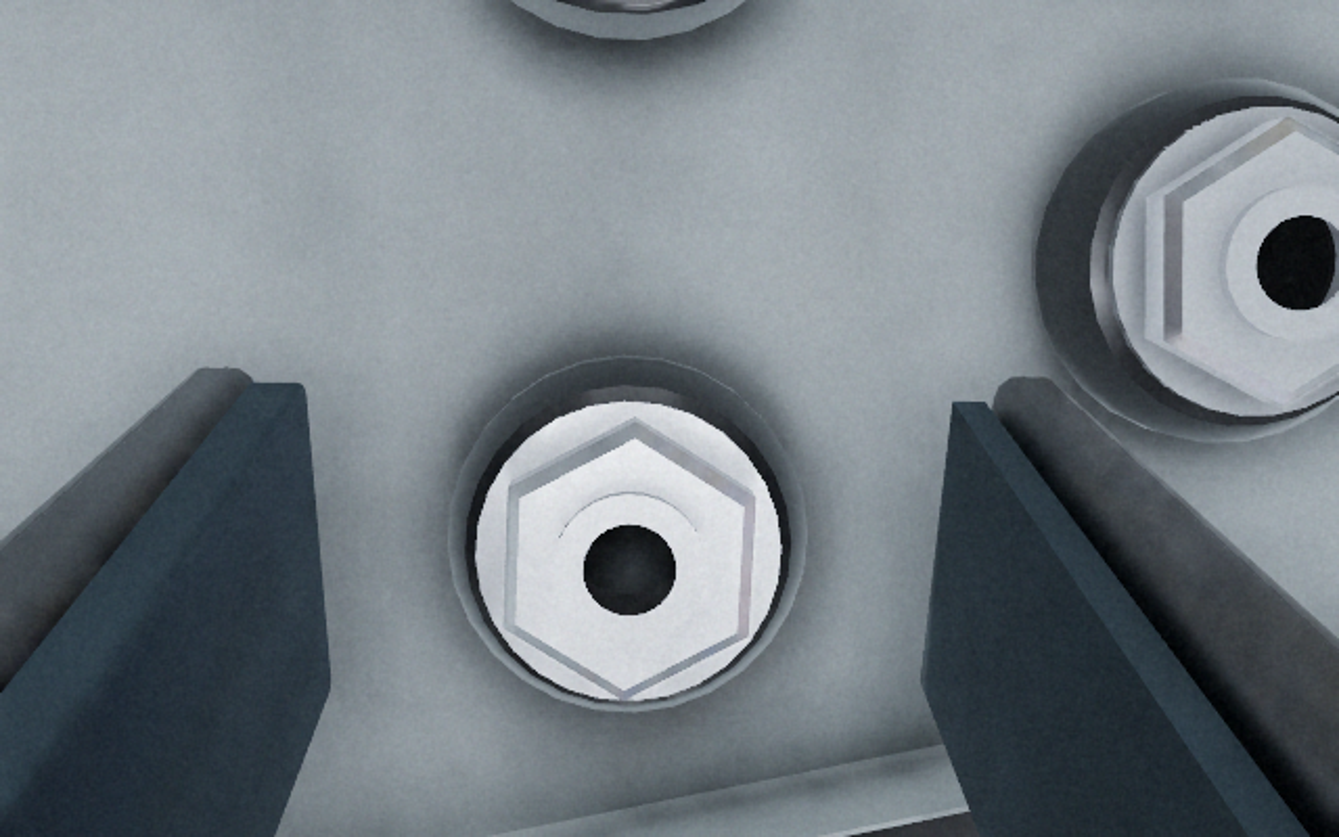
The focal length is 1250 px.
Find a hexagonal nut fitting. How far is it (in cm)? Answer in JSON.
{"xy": [716, 616], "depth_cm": 9.5}
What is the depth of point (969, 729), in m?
0.072
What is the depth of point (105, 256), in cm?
10.4
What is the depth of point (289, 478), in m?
0.071
